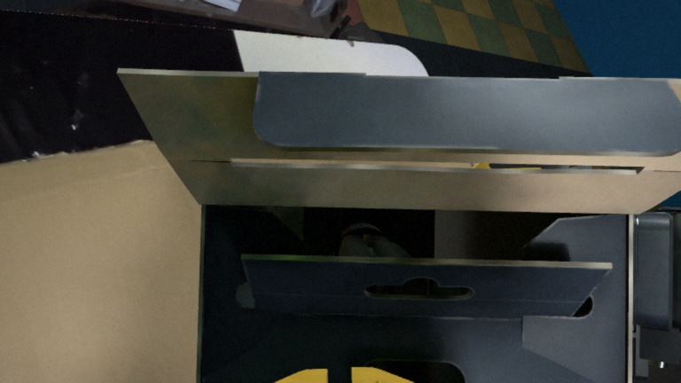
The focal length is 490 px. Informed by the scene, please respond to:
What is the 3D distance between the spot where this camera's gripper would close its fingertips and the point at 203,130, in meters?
0.058

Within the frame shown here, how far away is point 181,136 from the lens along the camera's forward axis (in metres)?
0.106

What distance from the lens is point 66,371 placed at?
1.414 ft

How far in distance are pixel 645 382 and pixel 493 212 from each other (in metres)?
1.258

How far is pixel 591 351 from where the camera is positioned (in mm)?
143

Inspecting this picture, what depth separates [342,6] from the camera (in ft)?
5.913

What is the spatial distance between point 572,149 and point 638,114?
15mm

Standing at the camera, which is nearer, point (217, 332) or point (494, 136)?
point (494, 136)

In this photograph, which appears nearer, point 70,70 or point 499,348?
point 499,348

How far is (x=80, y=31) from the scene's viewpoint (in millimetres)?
582

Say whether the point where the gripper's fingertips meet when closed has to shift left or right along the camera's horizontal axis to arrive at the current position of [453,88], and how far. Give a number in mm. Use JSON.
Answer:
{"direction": "right", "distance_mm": 20}

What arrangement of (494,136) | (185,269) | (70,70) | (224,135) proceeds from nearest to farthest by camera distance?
(494,136) < (224,135) < (185,269) < (70,70)

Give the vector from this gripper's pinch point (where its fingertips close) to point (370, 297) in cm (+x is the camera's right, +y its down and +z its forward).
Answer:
(0.9, -0.6, 4.7)

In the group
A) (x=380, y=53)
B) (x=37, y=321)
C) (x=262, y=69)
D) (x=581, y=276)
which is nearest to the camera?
(x=581, y=276)

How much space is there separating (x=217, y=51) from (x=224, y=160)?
1.995 ft

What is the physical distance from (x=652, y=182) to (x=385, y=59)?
2.548 feet

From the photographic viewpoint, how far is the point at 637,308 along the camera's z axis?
0.577ft

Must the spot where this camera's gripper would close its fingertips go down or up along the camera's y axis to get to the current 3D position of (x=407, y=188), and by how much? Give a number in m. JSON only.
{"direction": "up", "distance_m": 0.037}

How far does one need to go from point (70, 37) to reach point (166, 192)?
0.724 ft

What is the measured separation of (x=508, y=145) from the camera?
0.261ft

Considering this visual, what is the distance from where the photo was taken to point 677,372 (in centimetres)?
116.5

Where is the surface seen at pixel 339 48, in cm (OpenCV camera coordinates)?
(-0.2, -23.8, 81.0)

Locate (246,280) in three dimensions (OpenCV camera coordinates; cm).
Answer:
(-2.8, 2.7, 14.6)

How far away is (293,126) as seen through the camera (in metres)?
0.082

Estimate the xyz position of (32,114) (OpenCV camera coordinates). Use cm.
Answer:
(-32.5, -8.1, 51.5)

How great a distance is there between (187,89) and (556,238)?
112 millimetres
